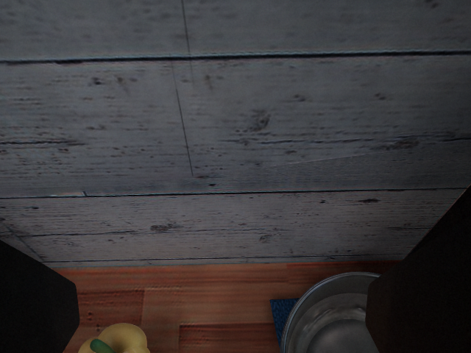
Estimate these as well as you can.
How far is the point at (260, 311) from the end of the gripper fingers?
24.1 centimeters

Along the direction of approach, how far does the point at (9, 52) lie ahead of the tips?
7.3 centimeters

pointing line of jaws within 3.5 centimeters of the point at (136, 195)
Reply YES or NO.
NO

